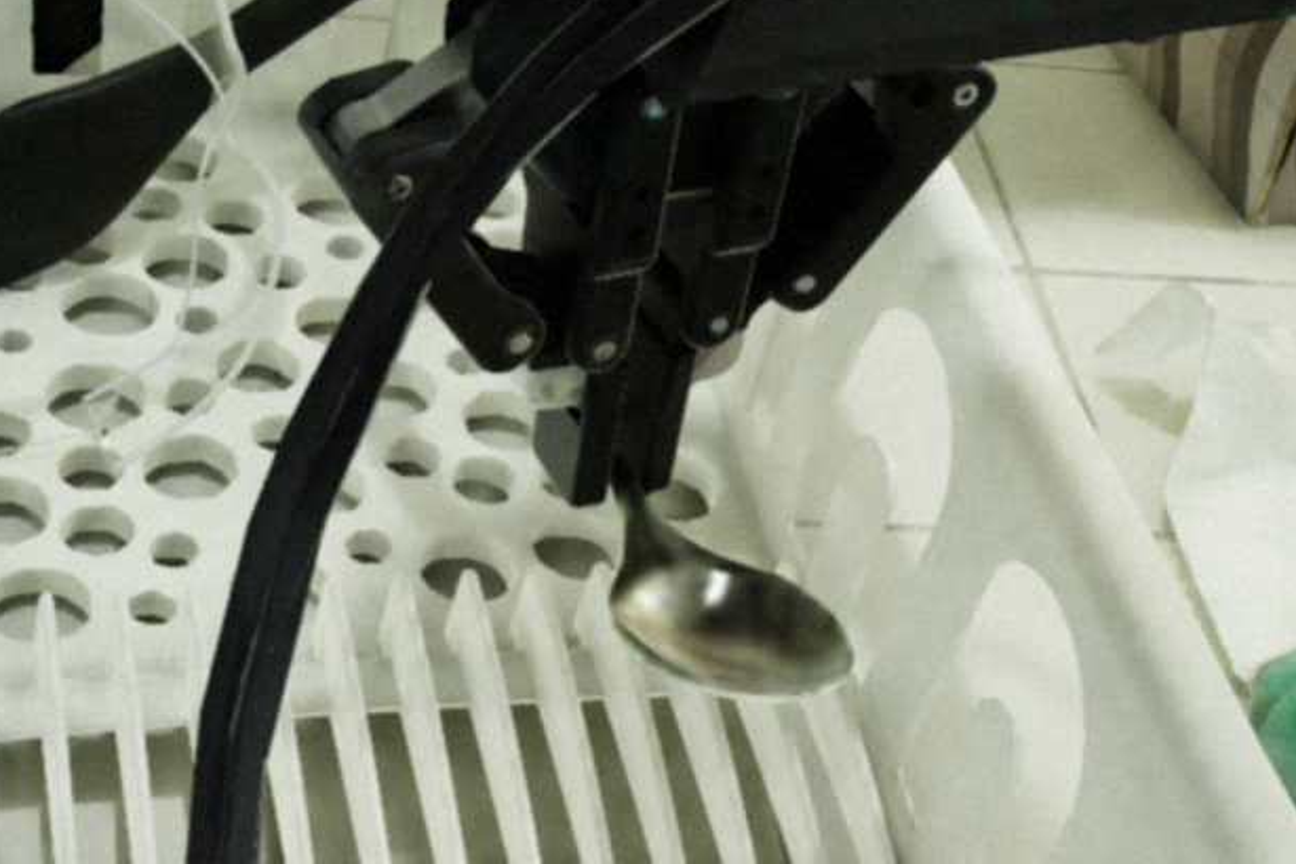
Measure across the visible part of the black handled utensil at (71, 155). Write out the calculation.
Actual size ~ 3.8 cm
Edge pixels: (33, 97), (113, 220)
Size in pixels = sqrt((113 - 33)**2 + (220 - 97)**2) = 147 px
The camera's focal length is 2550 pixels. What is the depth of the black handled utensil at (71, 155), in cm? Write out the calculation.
Distance = focal length * actual size / size in pixels = 2550 * 3.8 / 147 = 65.9 cm
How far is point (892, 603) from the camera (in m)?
0.627
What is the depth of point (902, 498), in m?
0.658
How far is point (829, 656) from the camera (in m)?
0.464
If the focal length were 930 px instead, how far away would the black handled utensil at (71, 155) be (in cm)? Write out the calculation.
Distance = focal length * actual size / size in pixels = 930 * 3.8 / 147 = 24.0 cm
